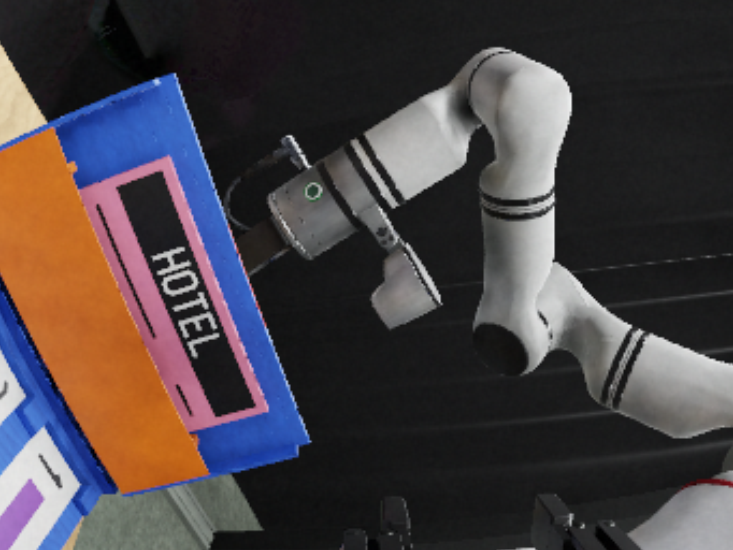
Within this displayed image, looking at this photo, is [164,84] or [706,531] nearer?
[164,84]

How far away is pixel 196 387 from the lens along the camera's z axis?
0.819 ft

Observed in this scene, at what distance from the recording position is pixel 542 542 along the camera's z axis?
0.575ft

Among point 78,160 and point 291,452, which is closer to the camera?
point 78,160

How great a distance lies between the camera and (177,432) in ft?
0.828

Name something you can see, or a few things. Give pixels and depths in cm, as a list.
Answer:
- pink card (125,213): 21.8 cm

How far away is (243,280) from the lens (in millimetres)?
238

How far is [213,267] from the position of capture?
0.770 ft

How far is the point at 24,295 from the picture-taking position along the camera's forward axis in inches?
8.66

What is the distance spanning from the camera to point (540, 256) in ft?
1.466

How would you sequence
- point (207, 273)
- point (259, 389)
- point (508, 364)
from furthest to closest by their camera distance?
point (508, 364), point (259, 389), point (207, 273)

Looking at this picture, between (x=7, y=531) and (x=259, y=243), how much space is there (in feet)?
0.842

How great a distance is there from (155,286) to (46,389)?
0.079 metres

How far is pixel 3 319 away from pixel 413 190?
274 mm

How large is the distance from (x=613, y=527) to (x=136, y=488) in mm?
217

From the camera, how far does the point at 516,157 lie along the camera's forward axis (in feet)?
1.263

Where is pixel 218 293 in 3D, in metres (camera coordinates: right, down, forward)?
(-0.060, 0.007, 0.235)

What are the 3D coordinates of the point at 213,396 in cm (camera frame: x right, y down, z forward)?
(-6.8, 5.4, 25.2)
